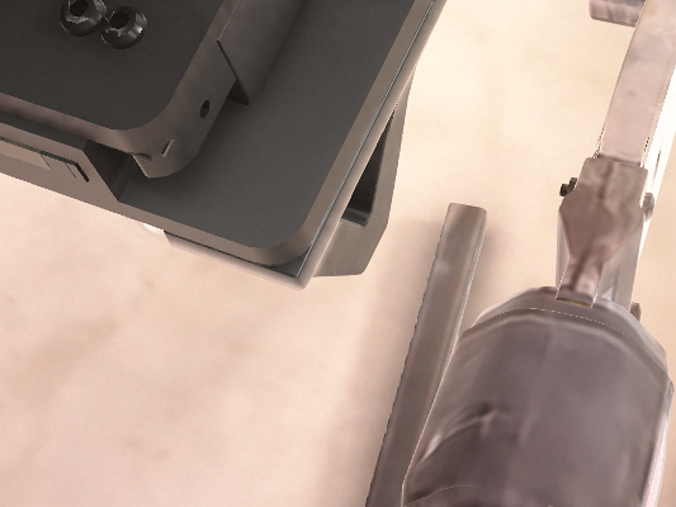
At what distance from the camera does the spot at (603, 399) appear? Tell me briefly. Maybe 42.7 centimeters.
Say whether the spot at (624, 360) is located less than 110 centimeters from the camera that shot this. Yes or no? Yes
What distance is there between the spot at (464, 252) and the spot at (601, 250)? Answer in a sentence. It's about 13.8 centimeters.
